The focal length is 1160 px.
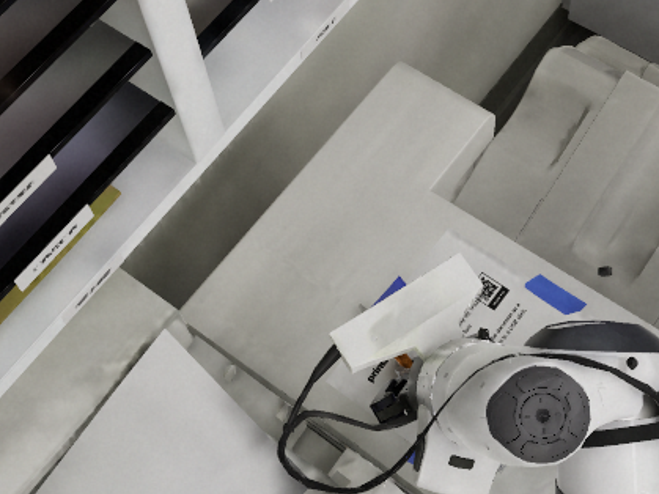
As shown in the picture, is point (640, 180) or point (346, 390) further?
point (640, 180)

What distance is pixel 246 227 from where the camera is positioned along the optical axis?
174.3 cm

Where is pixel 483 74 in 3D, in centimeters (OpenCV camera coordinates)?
(30.5, -34.0, 228.5)

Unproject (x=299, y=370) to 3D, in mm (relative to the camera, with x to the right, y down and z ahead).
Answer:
(-30, 125, 1176)

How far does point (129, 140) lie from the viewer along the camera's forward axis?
75.7 cm

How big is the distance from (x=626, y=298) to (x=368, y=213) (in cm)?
29.7

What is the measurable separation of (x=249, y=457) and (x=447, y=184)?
44.4 centimetres

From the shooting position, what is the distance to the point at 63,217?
0.73 metres

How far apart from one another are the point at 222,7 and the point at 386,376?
0.49 metres

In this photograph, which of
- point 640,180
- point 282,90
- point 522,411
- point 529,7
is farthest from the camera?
point 529,7

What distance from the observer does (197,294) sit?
4.007 feet

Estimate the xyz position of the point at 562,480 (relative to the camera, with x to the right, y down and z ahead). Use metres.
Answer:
(0.178, 0.179, 0.891)

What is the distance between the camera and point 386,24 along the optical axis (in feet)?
5.80

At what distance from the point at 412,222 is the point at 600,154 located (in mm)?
231

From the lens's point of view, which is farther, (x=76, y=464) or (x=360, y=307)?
(x=360, y=307)

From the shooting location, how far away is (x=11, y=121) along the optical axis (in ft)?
2.28

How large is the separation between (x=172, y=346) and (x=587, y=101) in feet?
1.86

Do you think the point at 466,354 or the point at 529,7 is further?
the point at 529,7

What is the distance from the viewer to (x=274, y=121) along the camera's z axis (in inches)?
64.22

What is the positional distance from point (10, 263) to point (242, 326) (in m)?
0.50

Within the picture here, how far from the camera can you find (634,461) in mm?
854

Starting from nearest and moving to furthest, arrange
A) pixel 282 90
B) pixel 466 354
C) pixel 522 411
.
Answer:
pixel 522 411 < pixel 466 354 < pixel 282 90

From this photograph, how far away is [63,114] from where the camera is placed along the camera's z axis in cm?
69.5
